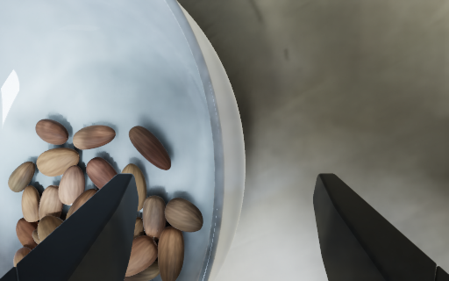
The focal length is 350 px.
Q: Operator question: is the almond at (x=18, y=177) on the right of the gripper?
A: no
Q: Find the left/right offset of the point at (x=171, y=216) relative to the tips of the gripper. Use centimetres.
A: left: 2.4 cm
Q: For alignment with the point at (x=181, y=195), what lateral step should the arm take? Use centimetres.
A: left: 2.0 cm
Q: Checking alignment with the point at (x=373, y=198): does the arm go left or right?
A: right
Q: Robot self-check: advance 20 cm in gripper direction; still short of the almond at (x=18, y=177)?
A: no
